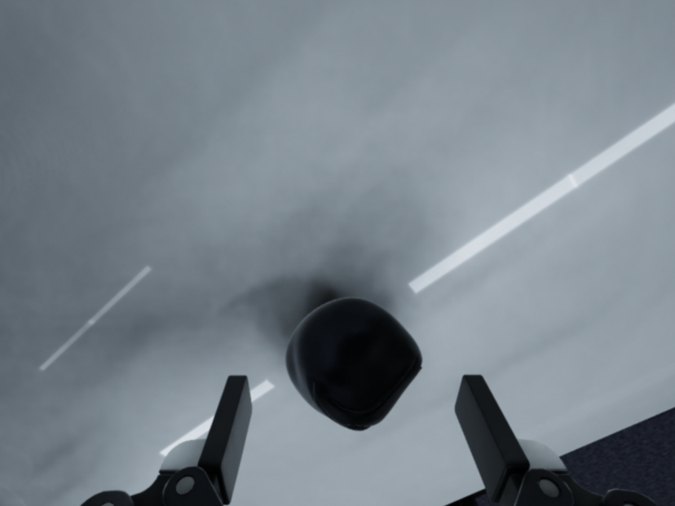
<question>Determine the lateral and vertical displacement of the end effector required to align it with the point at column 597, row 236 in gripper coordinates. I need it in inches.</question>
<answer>right by 4.4 in; up by 2.0 in</answer>
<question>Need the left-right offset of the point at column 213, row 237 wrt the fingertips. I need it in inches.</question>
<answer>left by 2.5 in</answer>
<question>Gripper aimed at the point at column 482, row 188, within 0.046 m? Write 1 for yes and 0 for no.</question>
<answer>0</answer>
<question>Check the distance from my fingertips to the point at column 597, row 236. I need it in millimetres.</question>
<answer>127 mm</answer>
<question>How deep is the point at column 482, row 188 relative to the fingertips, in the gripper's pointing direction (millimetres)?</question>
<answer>30 mm</answer>
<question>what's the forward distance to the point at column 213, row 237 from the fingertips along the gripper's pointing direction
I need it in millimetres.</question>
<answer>30 mm</answer>
